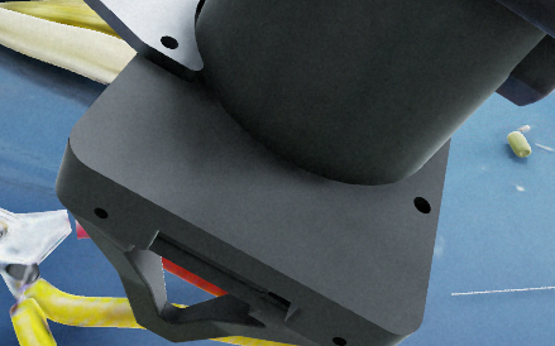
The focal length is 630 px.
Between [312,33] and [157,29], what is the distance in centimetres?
3.4

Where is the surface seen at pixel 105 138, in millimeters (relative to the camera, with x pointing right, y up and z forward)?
(-27, 5, 101)

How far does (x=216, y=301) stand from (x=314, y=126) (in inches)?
3.19

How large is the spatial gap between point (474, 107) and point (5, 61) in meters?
0.302

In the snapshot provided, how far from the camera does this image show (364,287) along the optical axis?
4.13 inches

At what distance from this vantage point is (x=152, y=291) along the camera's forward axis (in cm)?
16.9

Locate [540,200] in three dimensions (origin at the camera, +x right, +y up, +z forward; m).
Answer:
(0.134, -0.014, 0.318)

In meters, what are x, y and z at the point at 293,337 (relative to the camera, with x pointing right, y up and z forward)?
(0.004, -0.037, 0.142)

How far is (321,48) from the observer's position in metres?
0.098

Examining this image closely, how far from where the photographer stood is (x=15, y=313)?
19.4cm

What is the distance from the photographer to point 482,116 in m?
0.362

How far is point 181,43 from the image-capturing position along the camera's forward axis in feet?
0.383

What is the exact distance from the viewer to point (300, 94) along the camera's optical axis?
0.104m

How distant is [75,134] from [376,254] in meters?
0.054

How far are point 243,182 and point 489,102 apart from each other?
0.983ft

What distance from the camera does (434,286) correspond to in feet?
0.895

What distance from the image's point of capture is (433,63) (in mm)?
95

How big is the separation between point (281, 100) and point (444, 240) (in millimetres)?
205
